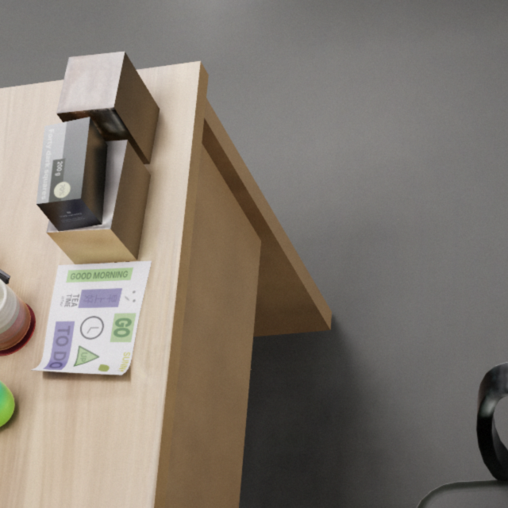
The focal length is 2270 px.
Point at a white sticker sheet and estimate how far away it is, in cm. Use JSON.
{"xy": [92, 296], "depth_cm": 315.0}
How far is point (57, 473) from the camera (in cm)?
302.6
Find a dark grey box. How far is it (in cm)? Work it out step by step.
Position in the image: (71, 178)
Edge pixels: (68, 230), (75, 119)
Apparent size = √((75 - 68)² + (230 - 119)²) = 111 px
Physical size ≈ 15.1 cm
Depth = focal length × physical size / apparent size = 2270 × 15.1 / 111 = 308.8 cm
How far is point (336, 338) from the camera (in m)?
3.858
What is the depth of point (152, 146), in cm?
324.3
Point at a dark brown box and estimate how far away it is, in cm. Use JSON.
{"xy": [119, 194], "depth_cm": 311.3}
